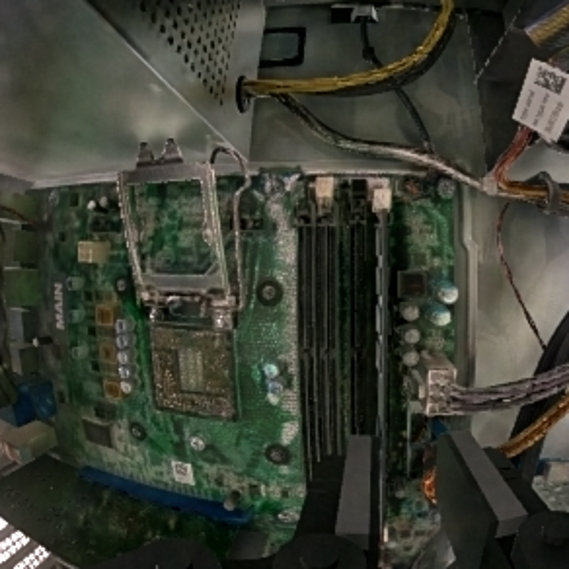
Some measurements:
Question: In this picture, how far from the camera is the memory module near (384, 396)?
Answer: It's 0.110 meters away.

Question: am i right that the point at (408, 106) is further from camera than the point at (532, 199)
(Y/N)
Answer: Y

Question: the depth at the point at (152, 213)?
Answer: Roughly 0.158 meters from the viewpoint.

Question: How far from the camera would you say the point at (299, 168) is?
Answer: Depth: 0.149 meters.

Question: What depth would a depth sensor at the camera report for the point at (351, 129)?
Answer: The point at (351, 129) sits about 0.147 meters away.

